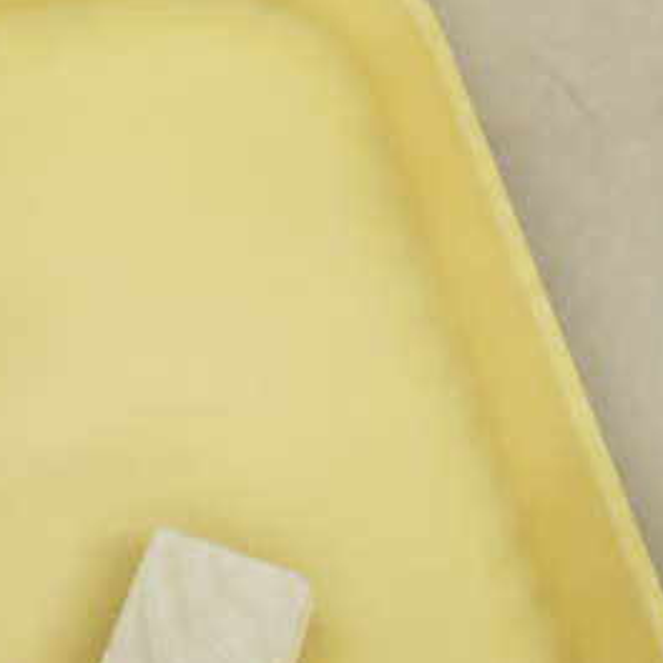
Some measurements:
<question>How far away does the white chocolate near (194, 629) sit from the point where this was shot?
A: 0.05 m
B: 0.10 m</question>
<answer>B</answer>
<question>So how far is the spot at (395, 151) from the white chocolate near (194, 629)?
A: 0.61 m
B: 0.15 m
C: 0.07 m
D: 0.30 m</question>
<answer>C</answer>
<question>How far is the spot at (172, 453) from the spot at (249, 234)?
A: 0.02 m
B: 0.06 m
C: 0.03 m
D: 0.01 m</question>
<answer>C</answer>
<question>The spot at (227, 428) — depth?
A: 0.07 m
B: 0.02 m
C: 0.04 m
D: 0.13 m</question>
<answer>D</answer>
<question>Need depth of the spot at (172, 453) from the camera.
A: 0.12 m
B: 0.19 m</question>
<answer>A</answer>
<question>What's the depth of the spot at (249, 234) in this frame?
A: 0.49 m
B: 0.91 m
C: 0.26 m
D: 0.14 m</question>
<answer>D</answer>
